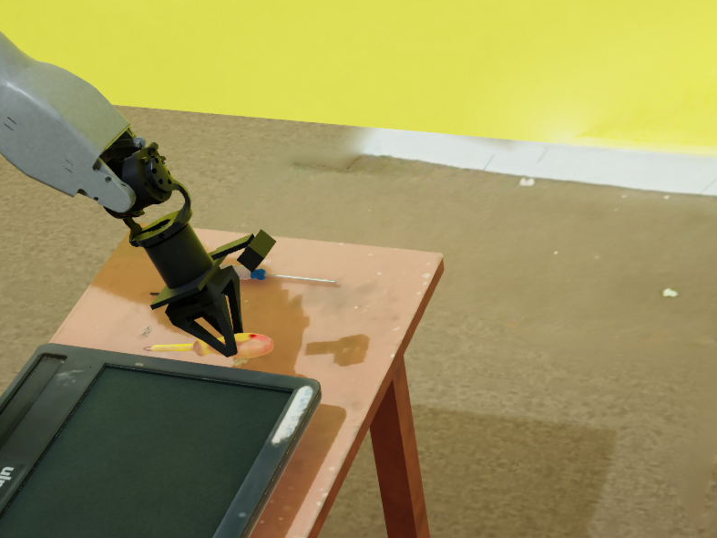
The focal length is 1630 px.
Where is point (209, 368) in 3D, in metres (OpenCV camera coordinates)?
(-0.168, 0.112, 1.838)

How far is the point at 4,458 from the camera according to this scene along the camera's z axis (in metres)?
1.764

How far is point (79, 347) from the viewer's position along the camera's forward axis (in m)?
1.899

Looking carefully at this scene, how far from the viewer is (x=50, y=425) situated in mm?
1797

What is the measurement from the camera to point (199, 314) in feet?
5.910

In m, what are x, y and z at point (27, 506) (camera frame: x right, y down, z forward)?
(-0.343, 0.246, 1.707)

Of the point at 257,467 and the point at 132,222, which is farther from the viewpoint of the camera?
the point at 132,222

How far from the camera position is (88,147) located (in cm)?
172.0

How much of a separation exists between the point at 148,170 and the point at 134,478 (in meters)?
0.326

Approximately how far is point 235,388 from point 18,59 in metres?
0.425

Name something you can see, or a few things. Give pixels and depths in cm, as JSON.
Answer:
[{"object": "yellow screwdriver", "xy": [253, 345], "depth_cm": 182.2}]

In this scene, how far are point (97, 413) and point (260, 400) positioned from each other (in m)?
0.181

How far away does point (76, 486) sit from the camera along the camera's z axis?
172.1cm

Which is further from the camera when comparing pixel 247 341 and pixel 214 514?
pixel 247 341

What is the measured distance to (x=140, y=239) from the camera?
1.781m

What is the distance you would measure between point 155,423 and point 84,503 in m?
0.129

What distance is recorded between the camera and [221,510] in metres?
1.664
